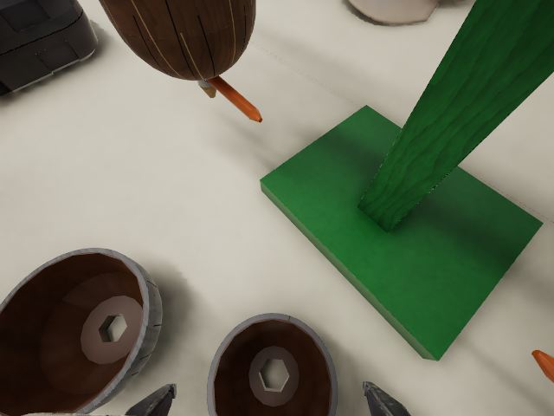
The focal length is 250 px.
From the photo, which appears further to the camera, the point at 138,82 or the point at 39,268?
the point at 138,82

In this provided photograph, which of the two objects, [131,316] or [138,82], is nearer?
[131,316]

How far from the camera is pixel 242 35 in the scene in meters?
0.115

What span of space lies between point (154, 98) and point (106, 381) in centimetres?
23.9

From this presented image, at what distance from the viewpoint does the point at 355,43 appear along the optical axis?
0.285 metres

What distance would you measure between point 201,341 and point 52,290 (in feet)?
0.284

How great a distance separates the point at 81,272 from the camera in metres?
0.140

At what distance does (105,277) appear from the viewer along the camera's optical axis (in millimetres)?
149

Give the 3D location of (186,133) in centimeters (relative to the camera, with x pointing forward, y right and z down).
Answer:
(22.7, -8.4, -6.9)

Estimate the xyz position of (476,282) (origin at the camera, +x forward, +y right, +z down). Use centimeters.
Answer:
(14.5, 11.8, 4.4)

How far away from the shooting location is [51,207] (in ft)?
0.636

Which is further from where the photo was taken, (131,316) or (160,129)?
(160,129)

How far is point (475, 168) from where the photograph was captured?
202 millimetres

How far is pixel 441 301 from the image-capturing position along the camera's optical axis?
0.462 ft

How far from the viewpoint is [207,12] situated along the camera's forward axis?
0.317 feet

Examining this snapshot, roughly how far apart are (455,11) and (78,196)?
18.49 inches

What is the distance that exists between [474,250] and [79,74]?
0.400m

